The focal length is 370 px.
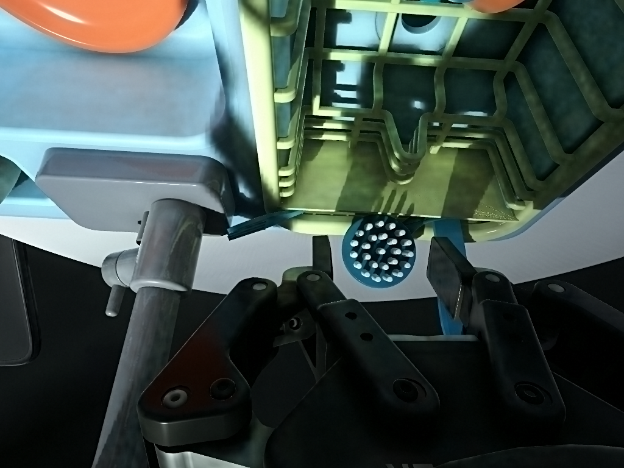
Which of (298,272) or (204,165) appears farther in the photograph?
(204,165)

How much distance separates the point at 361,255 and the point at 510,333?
4.14 inches

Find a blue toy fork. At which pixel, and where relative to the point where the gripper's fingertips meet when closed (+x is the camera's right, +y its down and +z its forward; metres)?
(270,219), offset (-0.052, -0.016, 0.010)

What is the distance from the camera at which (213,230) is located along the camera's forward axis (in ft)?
0.638

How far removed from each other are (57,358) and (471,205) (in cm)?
131.6

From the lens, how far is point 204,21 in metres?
0.170

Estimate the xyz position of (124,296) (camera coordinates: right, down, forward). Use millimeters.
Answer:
(-587, 196, 1146)

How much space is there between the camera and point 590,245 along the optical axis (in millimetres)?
444

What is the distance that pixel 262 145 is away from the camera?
14.6 centimetres

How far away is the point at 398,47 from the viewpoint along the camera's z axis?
181 mm

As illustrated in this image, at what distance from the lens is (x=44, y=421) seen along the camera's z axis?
1.024 metres

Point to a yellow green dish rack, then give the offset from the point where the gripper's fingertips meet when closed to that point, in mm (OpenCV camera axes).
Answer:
(325, 188), offset (-24, -33, 21)

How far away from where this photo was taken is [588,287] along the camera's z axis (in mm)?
893

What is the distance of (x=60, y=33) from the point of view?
0.544 feet

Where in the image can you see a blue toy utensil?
(379, 252)

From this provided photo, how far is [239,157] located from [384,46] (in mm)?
86

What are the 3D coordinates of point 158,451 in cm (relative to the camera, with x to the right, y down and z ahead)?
(-3.2, 4.6, 7.7)

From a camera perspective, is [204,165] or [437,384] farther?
[204,165]

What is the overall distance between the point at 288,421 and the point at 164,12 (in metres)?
0.167
